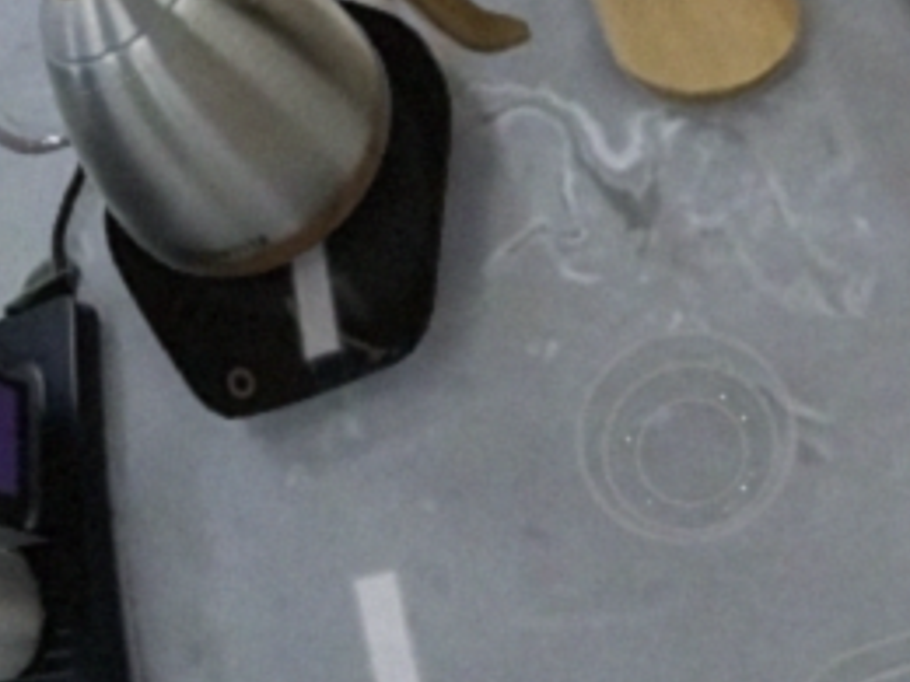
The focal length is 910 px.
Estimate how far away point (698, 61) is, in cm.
42.6
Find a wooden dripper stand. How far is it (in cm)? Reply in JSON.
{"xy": [691, 8], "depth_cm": 44.0}
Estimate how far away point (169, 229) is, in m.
0.362
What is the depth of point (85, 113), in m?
0.323
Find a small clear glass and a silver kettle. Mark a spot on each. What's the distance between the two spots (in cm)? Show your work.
Small clear glass: pixel (694, 424), depth ≈ 36.1 cm
Silver kettle: pixel (218, 183), depth ≈ 34.7 cm
Gap in the image plane ≈ 21.5 cm
Depth gap = 36.1 − 34.7 = 1.4 cm
Total distance = √(gap in the image plane² + depth gap²) = √(21.5² + 1.4²) = 21.5 cm
